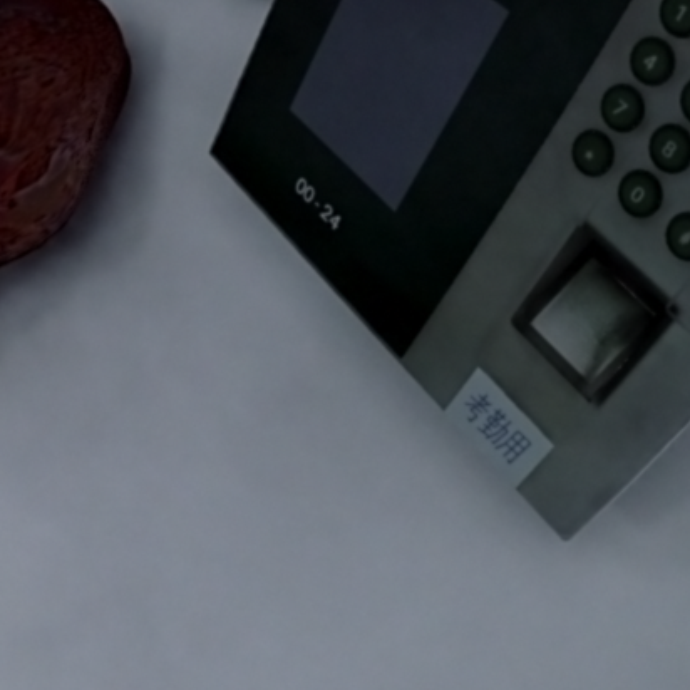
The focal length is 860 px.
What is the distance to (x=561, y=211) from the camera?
0.592ft

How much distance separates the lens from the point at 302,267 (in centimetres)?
26.3

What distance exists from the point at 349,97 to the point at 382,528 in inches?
4.55

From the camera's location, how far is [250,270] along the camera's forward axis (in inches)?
10.48

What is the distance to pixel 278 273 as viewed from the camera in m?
0.264

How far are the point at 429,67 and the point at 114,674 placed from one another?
0.187 m

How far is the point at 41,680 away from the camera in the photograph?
0.235m

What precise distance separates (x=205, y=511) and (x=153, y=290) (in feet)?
0.241

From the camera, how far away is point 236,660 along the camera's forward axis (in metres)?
0.229

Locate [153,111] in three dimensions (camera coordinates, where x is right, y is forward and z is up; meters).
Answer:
(-0.069, 0.293, 0.083)

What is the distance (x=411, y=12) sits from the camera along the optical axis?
19.2 cm

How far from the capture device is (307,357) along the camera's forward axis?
25.4 centimetres

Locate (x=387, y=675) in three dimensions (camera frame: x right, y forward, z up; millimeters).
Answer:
(12, 221, -89)

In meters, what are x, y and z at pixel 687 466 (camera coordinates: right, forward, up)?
(0.094, 0.224, -0.035)

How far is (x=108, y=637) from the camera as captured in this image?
0.236 m
